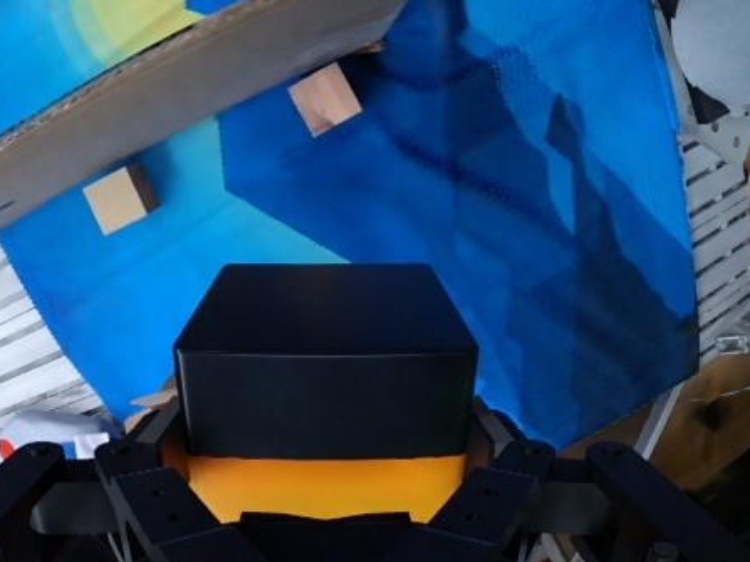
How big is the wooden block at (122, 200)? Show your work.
Real span ≈ 4.8 cm
Edge pixels: (110, 174), (133, 221)
Span in pixels = √((133 − 110)² + (221 − 174)²) = 52 px
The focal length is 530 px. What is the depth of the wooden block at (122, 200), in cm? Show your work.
Distance = focal length × real span ÷ span in pixels = 530 × 4.8 ÷ 52 = 48.9 cm
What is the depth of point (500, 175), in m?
0.52
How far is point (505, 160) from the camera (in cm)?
51.4
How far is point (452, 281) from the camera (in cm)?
53.7
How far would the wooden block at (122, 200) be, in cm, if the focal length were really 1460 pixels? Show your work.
Distance = focal length × real span ÷ span in pixels = 1460 × 4.8 ÷ 52 = 134.8 cm
